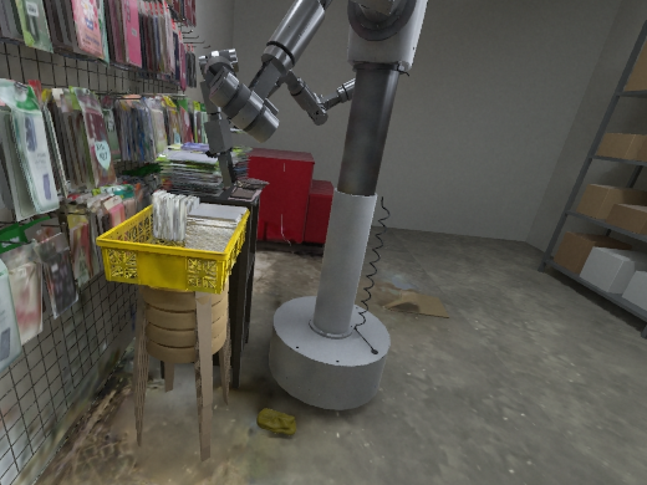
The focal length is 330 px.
Input: So how far away from us is the surface at (297, 6) in this picture? Round it.
Output: Approximately 70 cm.
Input: Estimate the camera's range to the yellow plastic crate at (171, 264). Round it.
Output: Approximately 75 cm.
Input: What is the Euclidean distance between the surface at (31, 96) and the hanging pack at (100, 151)? Round it.
Output: Looks like 19 cm.
Input: Estimate depth: the hanging pack at (100, 151). Round it.
Output: Roughly 71 cm.
Input: Would the surface at (453, 299) be more than 120 cm from the camera in this shot? Write 1 for yes and 0 for no.
Output: 1
